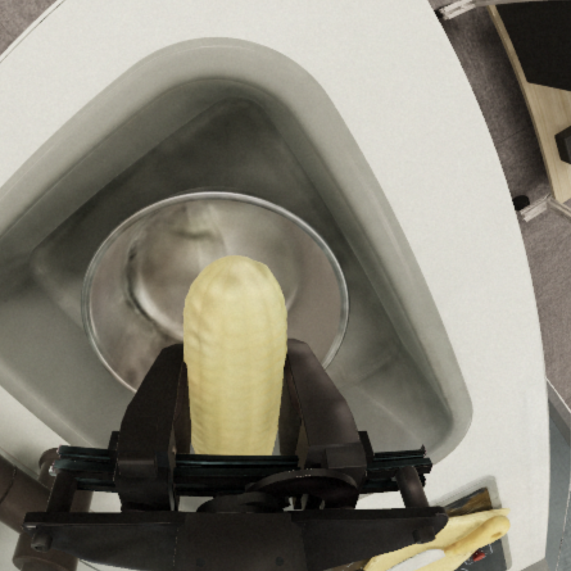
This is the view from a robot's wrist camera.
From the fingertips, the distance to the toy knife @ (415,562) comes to 0.271m.
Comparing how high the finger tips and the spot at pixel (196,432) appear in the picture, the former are higher.
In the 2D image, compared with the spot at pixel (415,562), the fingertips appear higher.
